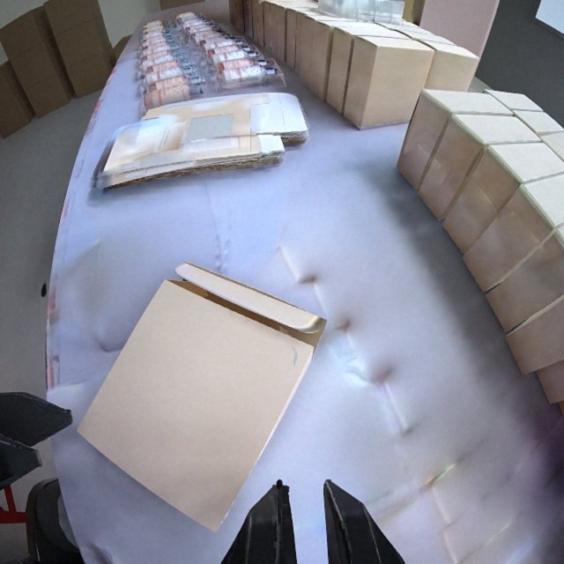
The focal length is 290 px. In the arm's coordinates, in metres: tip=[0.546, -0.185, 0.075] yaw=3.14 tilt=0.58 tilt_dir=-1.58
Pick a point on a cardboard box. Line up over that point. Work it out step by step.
Cardboard box: at (168, 400)
Going straight down, the gripper lands at: (294, 462)
Gap right in the image ≈ -0.062 m
Gap up in the image ≈ 0.032 m
Image right, in the arm's axes = (cos(yaw), sin(yaw)) = (cos(3.14), sin(3.14)) = (-1.000, 0.002)
Image up, in the arm's axes = (-sin(yaw), cos(yaw)) = (-0.002, -1.000)
Move = gap right × image right + gap up × image up = -0.062 × (-1.000, 0.002) + 0.032 × (-0.002, -1.000) = (0.062, -0.032) m
New position = tip + move = (0.546, -0.185) + (0.062, -0.032) = (0.608, -0.217) m
Distance to move = √(0.062² + (-0.032)²) = 0.070 m
Lined up already (within 0.02 m)? 0.070 ≥ 0.02, so no
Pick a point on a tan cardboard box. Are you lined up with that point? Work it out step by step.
Tan cardboard box: at (382, 81)
Going straight down, the gripper lands at: (294, 462)
Gap right in the image ≈ 0.098 m
Gap up in the image ≈ 0.320 m
Image right, in the arm's axes = (cos(yaw), sin(yaw)) = (cos(3.14), sin(3.14)) = (-1.000, 0.002)
Image up, in the arm's axes = (-sin(yaw), cos(yaw)) = (-0.002, -1.000)
Move = gap right × image right + gap up × image up = 0.098 × (-1.000, 0.002) + 0.320 × (-0.002, -1.000) = (-0.099, -0.320) m
New position = tip + move = (0.546, -0.185) + (-0.099, -0.320) = (0.447, -0.505) m
Distance to move = √((-0.099)² + (-0.320)²) = 0.335 m
Lined up (within 0.02 m)? 0.335 ≥ 0.02, so no
